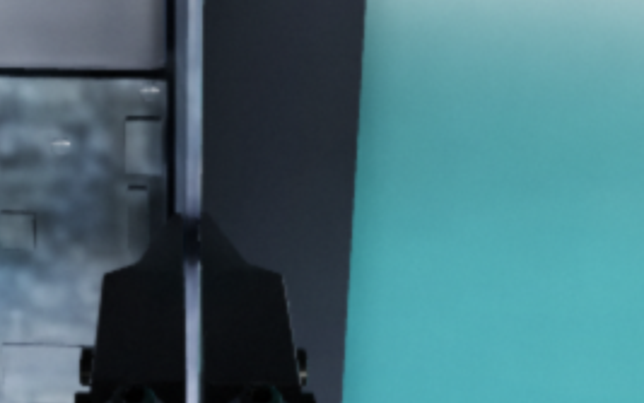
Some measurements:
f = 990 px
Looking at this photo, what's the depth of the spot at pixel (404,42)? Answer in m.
0.226 meters or so.
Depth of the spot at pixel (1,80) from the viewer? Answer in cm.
Around 17.3 centimeters.
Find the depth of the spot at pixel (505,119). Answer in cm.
23.7 centimeters.
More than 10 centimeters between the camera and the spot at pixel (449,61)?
Yep
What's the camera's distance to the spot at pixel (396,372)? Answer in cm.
It's 26.5 centimeters away.
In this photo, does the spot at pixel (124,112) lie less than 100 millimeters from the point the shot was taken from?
Nope
